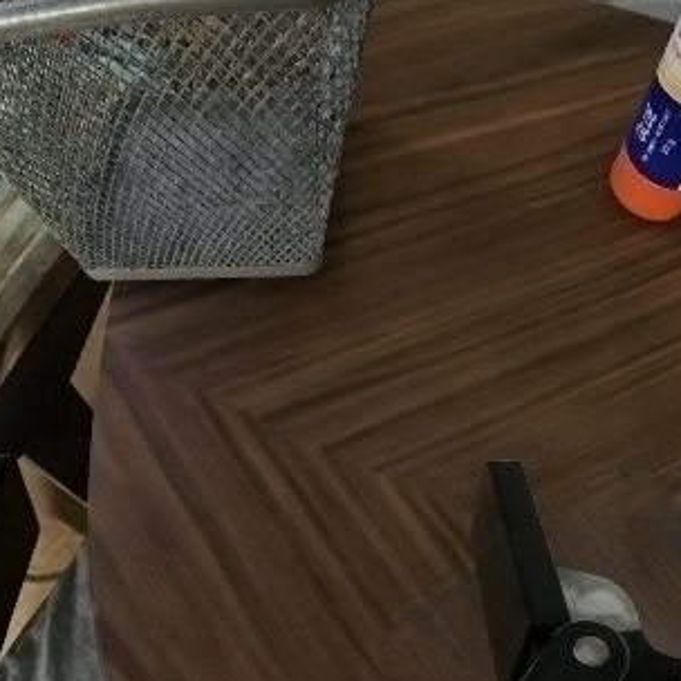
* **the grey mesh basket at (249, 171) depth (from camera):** 15.4 cm.
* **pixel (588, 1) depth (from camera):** 26.4 cm.
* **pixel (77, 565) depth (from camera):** 69.0 cm.
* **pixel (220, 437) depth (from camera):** 18.7 cm.
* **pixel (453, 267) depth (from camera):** 20.9 cm.
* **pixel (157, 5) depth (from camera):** 10.2 cm.
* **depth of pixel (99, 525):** 17.6 cm.
